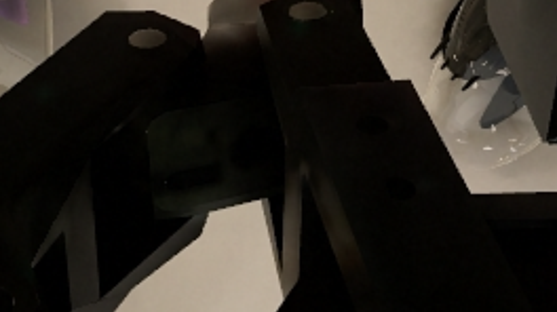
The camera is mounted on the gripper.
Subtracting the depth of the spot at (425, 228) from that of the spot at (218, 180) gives 0.04 m.
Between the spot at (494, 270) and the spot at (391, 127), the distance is 0.02 m.
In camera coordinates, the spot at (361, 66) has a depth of 0.11 m.
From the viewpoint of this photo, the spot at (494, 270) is 0.08 m away.
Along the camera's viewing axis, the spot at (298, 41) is 0.12 m out.
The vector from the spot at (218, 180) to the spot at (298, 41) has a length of 0.02 m.
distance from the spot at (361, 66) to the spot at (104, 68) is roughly 0.03 m
